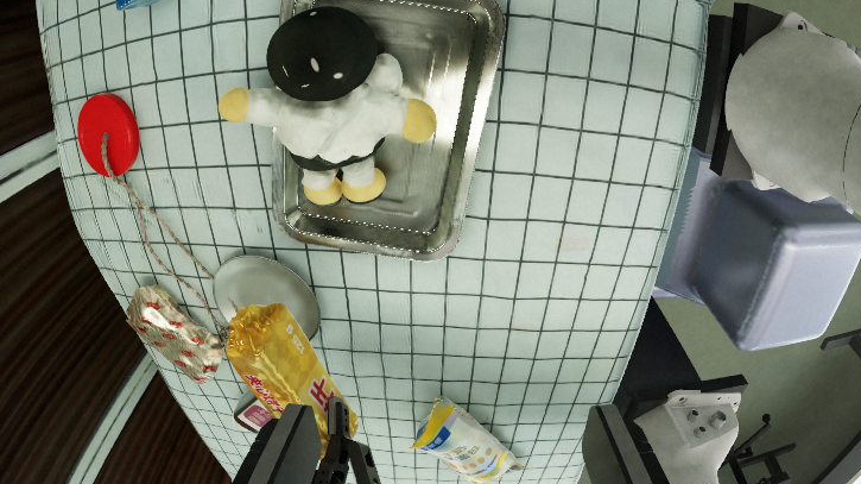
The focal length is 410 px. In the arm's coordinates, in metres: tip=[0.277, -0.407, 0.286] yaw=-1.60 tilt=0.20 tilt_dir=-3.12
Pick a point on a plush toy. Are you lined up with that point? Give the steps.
Plush toy: pixel (316, 99)
Going straight down, the gripper lands at: (451, 154)
Offset right in the picture ≈ -0.094 m
Offset up in the picture ≈ 0.064 m
Picture right, in the arm's axes = (cos(yaw), sin(yaw)) = (cos(-1.60), sin(-1.60)) = (-0.029, -1.000)
Picture up, in the arm's axes = (-sin(yaw), cos(yaw)) = (1.000, -0.029)
Move = offset right · picture right + offset up · picture up = -0.094 · (-0.029, -1.000) + 0.064 · (1.000, -0.029) = (0.067, 0.092) m
Target = tip + move = (0.277, -0.407) + (0.067, 0.092) = (0.344, -0.315) m
Distance to move = √(0.067² + 0.092²) = 0.114 m
Lined up (within 0.02 m)? 0.114 ≥ 0.02, so no
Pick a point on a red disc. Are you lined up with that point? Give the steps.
Red disc: pixel (119, 143)
Going straight down, the gripper lands at: (451, 154)
Offset right in the picture ≈ -0.343 m
Offset up in the picture ≈ 0.040 m
Picture right, in the arm's axes = (cos(yaw), sin(yaw)) = (cos(-1.60), sin(-1.60)) = (-0.029, -1.000)
Picture up, in the arm's axes = (-sin(yaw), cos(yaw)) = (1.000, -0.029)
Move = offset right · picture right + offset up · picture up = -0.343 · (-0.029, -1.000) + 0.040 · (1.000, -0.029) = (0.050, 0.342) m
Target = tip + move = (0.277, -0.407) + (0.050, 0.342) = (0.327, -0.065) m
Distance to move = √(0.050² + 0.342²) = 0.346 m
Lined up (within 0.02 m)? 0.346 ≥ 0.02, so no
